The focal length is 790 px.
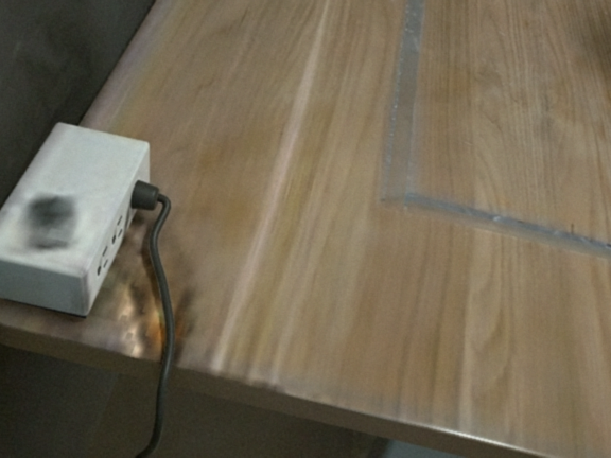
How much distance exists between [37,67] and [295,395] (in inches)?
13.51

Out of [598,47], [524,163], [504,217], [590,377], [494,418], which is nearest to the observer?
[494,418]

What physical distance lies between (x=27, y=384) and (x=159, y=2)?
1.312 ft

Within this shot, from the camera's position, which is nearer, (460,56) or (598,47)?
(460,56)

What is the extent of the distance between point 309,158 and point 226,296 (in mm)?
174

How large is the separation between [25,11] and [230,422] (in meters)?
1.032

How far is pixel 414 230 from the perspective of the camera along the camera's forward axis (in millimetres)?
650

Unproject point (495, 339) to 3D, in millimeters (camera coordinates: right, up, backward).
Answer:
(142, -83, -584)

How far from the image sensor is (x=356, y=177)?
2.243 ft

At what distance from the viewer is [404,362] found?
1.823 ft

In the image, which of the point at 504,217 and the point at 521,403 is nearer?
the point at 521,403

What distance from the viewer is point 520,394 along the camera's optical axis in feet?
1.815

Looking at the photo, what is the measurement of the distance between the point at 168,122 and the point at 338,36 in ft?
0.788

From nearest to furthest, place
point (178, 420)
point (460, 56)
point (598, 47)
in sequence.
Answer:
1. point (460, 56)
2. point (598, 47)
3. point (178, 420)

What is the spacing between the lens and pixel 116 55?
0.821 meters

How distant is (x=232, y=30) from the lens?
2.649 feet

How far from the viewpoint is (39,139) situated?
2.222 feet

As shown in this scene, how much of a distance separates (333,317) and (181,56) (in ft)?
1.075

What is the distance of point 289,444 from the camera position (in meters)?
1.465

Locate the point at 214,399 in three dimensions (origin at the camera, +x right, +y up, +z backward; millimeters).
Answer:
(-172, -324, -1505)

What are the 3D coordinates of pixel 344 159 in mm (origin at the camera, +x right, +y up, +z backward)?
(34, 62, -697)

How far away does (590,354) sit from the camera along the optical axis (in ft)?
1.937

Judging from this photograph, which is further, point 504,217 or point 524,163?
point 524,163
